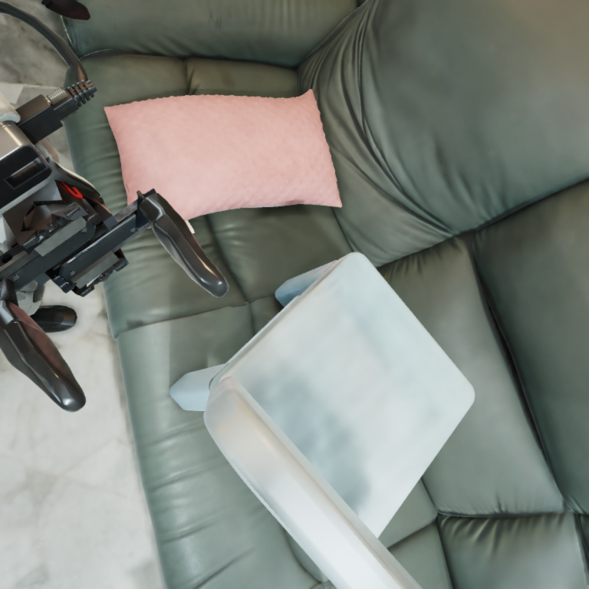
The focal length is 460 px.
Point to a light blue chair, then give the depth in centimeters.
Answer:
[395,397], 64.9 centimeters

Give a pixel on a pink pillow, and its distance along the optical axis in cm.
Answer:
(202, 164), 84.4 cm

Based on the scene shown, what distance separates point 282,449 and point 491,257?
76.5cm

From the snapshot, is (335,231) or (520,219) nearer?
(520,219)

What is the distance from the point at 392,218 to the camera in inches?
38.87

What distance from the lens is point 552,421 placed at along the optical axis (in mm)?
779

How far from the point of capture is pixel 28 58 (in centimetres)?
134.9

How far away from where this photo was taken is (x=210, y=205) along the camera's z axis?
2.837ft

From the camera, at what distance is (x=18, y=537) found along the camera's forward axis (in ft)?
3.519

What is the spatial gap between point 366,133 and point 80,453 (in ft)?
3.370

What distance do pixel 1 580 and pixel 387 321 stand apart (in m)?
1.081

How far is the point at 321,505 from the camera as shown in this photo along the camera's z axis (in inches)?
8.37

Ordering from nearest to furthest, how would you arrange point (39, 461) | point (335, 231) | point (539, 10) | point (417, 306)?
1. point (539, 10)
2. point (417, 306)
3. point (335, 231)
4. point (39, 461)

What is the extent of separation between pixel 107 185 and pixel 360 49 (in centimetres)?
58.0

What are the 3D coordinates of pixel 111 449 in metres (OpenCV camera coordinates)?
(-0.470, 0.399, 1.175)

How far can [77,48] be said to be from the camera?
910 mm

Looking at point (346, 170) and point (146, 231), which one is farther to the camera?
point (346, 170)

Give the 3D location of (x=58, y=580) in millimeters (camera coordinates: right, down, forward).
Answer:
(-556, 675, 1077)

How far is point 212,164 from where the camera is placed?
0.850 metres
